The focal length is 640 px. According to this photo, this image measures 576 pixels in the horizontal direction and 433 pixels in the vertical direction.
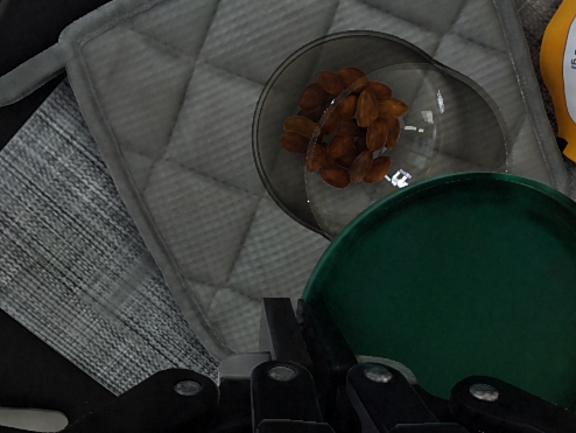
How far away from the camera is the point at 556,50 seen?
0.32 m

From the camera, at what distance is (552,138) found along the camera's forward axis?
33.7 cm

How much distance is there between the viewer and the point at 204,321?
336 millimetres

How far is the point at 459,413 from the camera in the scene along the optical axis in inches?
4.76

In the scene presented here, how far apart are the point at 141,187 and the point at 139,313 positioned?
72mm

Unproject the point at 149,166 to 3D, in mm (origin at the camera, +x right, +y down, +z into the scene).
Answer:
(-68, -25, 308)

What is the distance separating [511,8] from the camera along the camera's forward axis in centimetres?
31.3

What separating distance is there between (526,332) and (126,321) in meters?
0.22

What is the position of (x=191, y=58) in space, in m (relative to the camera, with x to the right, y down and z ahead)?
(-0.046, -0.075, 0.298)

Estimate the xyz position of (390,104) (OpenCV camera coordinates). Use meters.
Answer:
(0.047, -0.053, 0.301)

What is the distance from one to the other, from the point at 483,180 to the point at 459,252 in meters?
0.02

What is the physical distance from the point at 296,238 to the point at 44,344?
0.486ft

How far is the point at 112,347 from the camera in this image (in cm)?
34.1

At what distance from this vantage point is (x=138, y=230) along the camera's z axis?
0.33m

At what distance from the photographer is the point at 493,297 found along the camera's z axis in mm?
177

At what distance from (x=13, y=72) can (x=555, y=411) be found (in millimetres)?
262

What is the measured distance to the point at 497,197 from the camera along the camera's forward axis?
16.9 cm

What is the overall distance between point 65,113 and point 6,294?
0.10 meters
